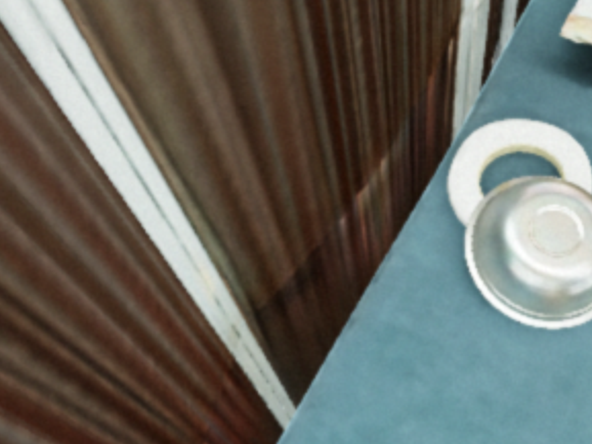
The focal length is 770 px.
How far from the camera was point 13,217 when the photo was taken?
1.223 ft

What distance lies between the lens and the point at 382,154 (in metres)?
0.799

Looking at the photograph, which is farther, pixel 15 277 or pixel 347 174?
pixel 347 174

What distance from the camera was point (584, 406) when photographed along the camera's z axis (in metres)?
0.570

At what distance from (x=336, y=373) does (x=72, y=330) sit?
9.15 inches

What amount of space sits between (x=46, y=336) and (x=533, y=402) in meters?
0.354

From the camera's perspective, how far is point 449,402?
0.584 metres

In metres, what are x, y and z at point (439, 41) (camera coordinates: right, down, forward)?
(0.158, -0.199, 0.823)

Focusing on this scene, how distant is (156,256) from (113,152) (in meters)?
0.101

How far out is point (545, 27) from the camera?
739 mm

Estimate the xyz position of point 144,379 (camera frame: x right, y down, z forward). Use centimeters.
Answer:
(-10.3, 10.7, 55.1)

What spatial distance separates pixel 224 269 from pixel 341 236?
167 millimetres

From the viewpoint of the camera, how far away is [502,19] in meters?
1.476

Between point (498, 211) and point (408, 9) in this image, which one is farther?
point (408, 9)

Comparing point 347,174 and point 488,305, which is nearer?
point 488,305

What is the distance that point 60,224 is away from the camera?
1.359ft

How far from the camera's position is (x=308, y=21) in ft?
1.771

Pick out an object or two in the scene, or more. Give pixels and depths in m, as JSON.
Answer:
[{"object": "white ring", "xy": [466, 201], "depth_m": 0.645}, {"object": "silver bowl", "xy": [541, 224], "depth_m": 0.585}]
